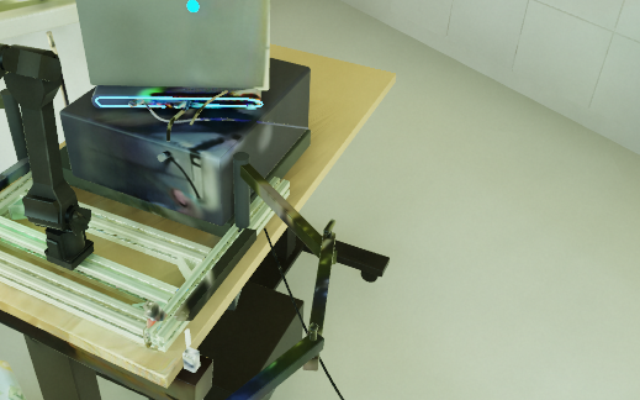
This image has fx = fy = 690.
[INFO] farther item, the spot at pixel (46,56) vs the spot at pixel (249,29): The spot at pixel (249,29)
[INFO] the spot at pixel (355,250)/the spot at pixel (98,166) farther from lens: The spot at pixel (355,250)
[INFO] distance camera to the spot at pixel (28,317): 4.0 feet
